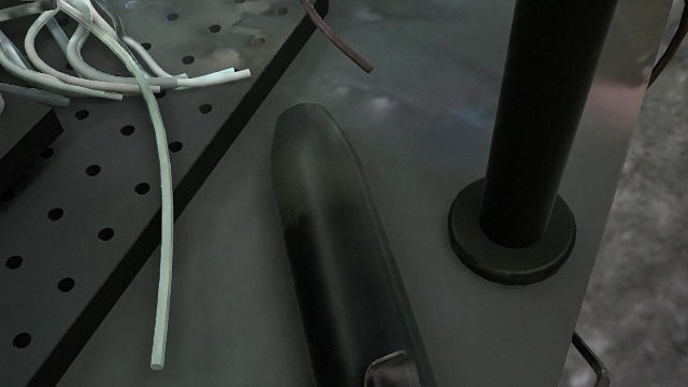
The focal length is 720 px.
1. Can you tell how far the black cylinder near column 321, row 234 is from the camera?
0.253 m
2. How far off is the spot at pixel column 612, row 113 from whoever took this picture?
0.337 m
3. Is the spot at pixel column 427, row 25 in excess of 0.54 m from the lens? Yes or no?
no
4. In terms of distance from the camera, by what margin does the spot at pixel column 660, row 286 exceed the spot at pixel column 305, row 253?
1.000 m
5. Distance of the spot at pixel column 589, row 356 from the lens?
0.291 m
6. Compared with the spot at pixel column 272, row 298, is the spot at pixel column 675, row 161 closer to the camera? Yes or no?
no
